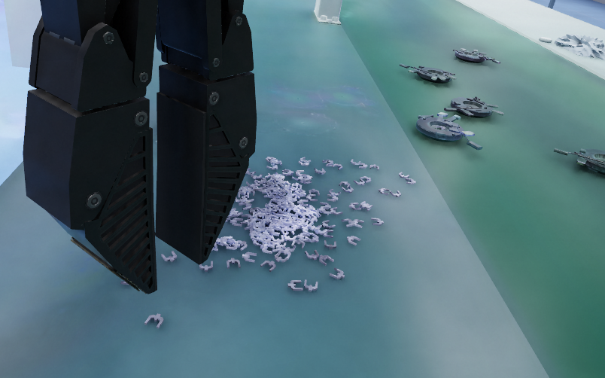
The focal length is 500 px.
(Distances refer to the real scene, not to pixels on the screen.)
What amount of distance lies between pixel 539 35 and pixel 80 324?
3.249ft

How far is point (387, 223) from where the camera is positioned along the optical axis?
310 millimetres

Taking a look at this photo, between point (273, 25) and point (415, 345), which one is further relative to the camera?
point (273, 25)

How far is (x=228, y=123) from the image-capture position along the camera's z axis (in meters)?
0.18

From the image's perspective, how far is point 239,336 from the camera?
21.5 cm

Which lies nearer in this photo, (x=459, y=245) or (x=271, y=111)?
(x=459, y=245)

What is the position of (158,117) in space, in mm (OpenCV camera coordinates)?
(-54, -26, 186)

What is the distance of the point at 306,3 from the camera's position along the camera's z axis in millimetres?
955

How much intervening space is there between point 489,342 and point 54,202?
192 millimetres

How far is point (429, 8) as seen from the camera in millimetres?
1102

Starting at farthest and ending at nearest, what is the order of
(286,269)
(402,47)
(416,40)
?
1. (416,40)
2. (402,47)
3. (286,269)

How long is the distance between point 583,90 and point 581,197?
1.116 feet

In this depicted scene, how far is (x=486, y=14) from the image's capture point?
111.7 cm

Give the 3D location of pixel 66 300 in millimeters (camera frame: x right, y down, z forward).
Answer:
(-103, 49, 219)

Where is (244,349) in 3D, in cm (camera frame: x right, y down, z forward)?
(-2.4, 6.6, 21.0)

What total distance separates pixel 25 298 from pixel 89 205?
0.331ft

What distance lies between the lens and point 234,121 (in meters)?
0.18

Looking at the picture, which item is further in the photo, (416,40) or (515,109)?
(416,40)

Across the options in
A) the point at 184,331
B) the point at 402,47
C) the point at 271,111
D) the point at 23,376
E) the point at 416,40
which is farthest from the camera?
the point at 416,40

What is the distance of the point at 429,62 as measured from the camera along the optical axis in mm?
684

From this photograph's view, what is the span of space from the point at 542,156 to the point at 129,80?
1.298 ft

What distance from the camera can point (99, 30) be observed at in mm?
127

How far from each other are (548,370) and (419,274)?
7.2 cm
